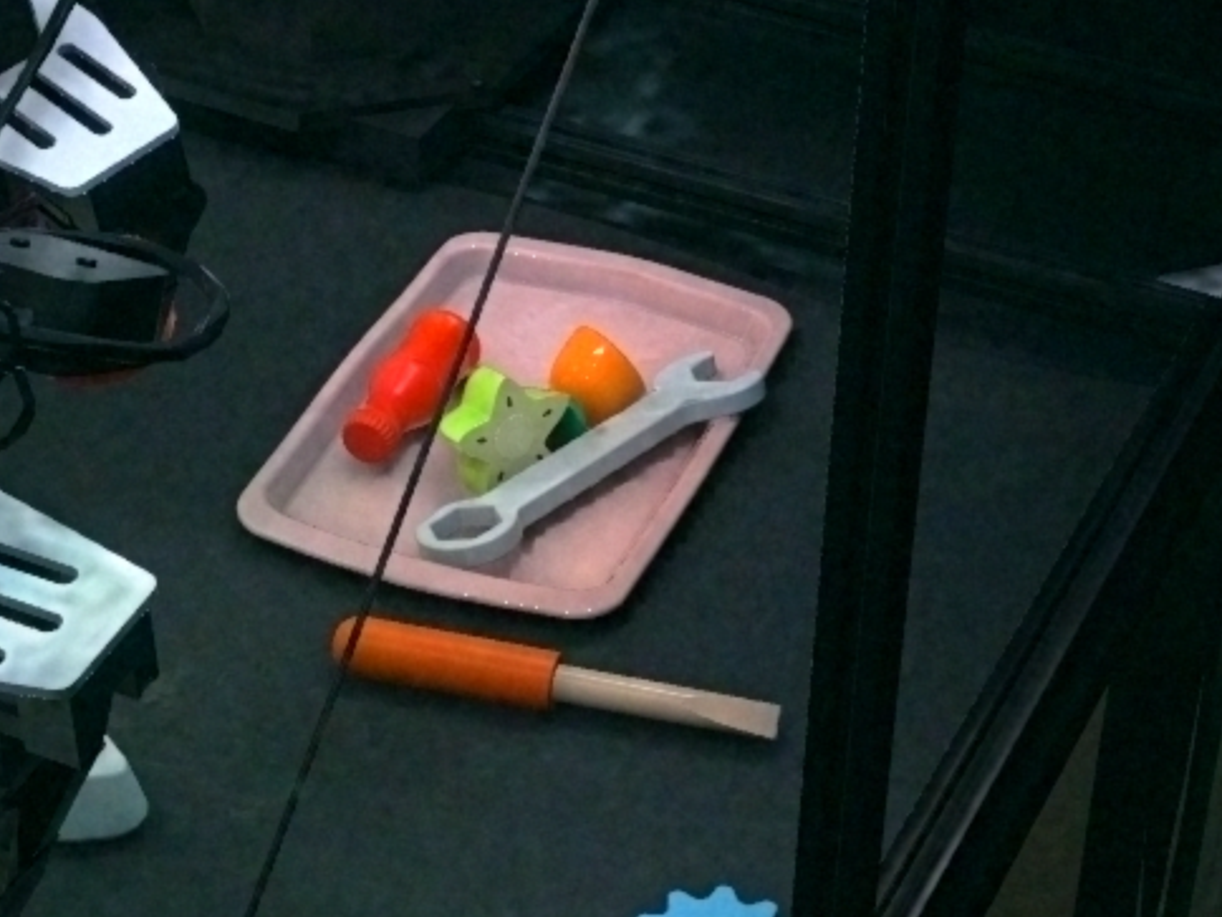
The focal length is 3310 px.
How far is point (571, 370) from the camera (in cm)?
124.0
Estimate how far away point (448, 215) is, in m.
1.382
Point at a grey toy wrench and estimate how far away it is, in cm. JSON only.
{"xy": [597, 453], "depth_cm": 121.8}
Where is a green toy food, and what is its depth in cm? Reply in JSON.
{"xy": [513, 428], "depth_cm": 121.2}
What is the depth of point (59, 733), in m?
0.752
